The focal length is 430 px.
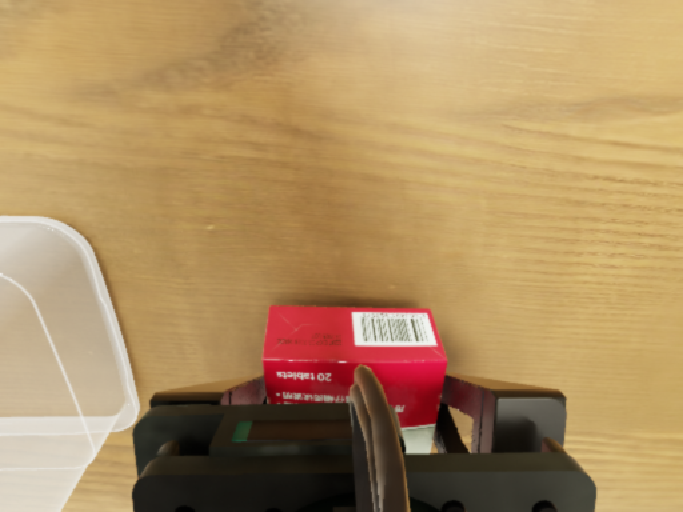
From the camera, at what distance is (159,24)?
0.150 m

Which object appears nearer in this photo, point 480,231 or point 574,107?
point 574,107

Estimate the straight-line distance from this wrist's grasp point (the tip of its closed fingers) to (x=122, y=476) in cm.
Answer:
18.1

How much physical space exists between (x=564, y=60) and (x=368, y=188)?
0.283 feet

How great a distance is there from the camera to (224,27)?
0.493ft

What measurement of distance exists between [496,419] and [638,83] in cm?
13.7

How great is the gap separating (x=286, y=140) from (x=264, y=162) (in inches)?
0.50

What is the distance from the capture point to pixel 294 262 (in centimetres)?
19.8

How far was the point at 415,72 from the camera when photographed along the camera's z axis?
15.9 cm

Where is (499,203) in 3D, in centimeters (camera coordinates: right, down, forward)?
(6.8, -2.3, 18.6)

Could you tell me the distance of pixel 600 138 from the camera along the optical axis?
0.172 meters

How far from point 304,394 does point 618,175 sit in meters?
0.157

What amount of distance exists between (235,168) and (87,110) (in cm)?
5.8

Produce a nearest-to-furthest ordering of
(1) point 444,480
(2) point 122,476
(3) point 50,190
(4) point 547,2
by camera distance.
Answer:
(1) point 444,480 < (4) point 547,2 < (3) point 50,190 < (2) point 122,476

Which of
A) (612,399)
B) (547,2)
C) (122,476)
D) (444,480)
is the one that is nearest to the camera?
(444,480)

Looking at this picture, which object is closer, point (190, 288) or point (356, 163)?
point (356, 163)

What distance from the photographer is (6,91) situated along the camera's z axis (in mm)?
159

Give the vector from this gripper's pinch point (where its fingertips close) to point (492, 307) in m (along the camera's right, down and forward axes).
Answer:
(0.072, -0.034, 0.013)

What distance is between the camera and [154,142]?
170 mm

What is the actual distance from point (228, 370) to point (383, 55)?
0.171 m

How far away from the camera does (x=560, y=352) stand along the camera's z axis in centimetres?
22.9

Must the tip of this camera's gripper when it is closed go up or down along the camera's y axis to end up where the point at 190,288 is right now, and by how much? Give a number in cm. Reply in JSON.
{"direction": "up", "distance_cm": 4.4}

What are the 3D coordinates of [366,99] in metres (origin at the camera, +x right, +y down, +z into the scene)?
(0.009, -0.060, 0.163)

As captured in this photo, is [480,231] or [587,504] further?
[480,231]

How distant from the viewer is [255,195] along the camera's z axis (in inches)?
7.15

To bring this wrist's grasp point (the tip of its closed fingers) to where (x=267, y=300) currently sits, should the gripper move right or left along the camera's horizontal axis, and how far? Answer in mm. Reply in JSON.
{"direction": "left", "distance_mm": 40}

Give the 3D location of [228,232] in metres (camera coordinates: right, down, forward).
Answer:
(-0.050, -0.010, 0.190)
